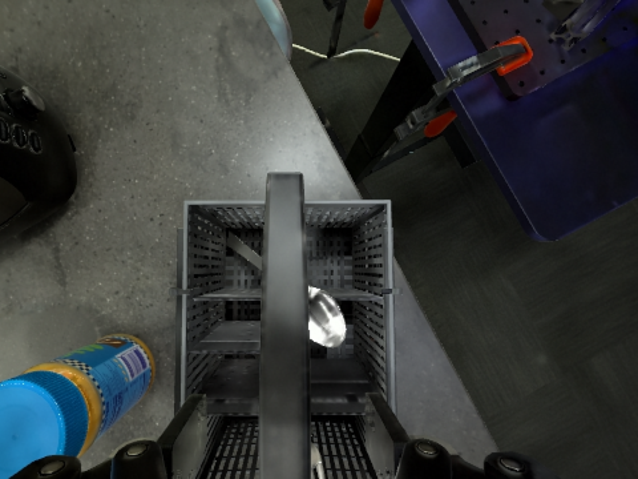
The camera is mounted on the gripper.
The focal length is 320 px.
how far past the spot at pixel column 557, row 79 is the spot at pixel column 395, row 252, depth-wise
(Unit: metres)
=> The spot at pixel column 395, row 252 sits deeper in the scene than the spot at pixel column 557, row 79, by 0.96 meters.
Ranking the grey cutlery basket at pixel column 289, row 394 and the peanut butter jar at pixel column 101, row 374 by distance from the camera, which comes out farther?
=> Of the two, the grey cutlery basket at pixel column 289, row 394 and the peanut butter jar at pixel column 101, row 374, the farther is the peanut butter jar.
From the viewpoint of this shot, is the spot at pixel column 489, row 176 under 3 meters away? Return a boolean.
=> True
